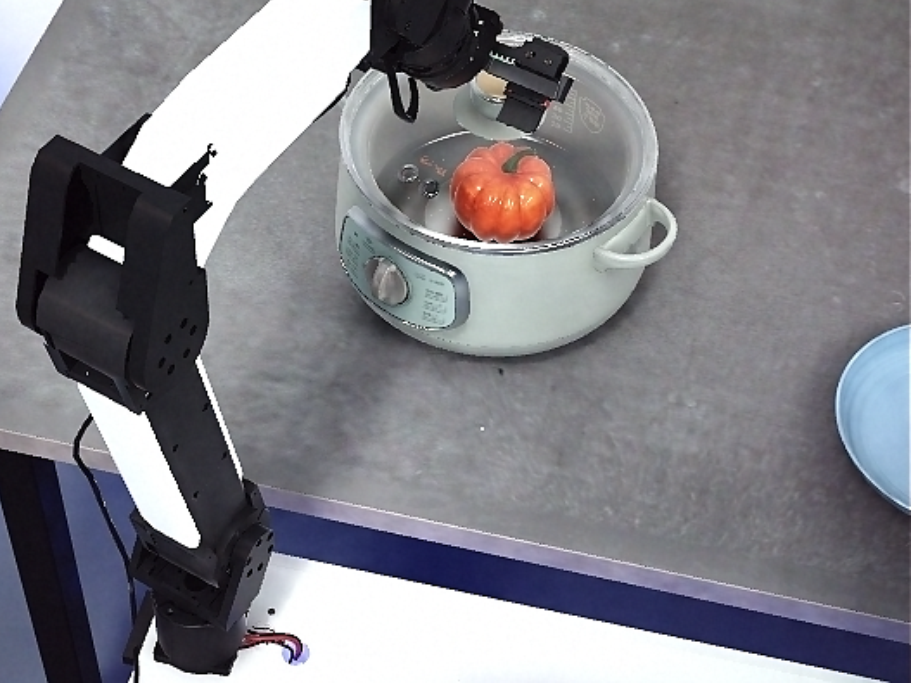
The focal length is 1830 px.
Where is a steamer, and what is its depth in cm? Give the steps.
Pixel: (441, 315)
Opposite edges: (340, 259), (673, 240)
Apparent size = √((673 − 340)² + (259 − 240)²) = 334 px
Actual size ≈ 24.8 cm
Depth = focal length × actual size ÷ apparent size = 1830 × 24.8 ÷ 334 = 135.9 cm
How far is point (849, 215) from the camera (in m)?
1.516
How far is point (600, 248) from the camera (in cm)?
132.8
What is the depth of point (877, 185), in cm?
153.8
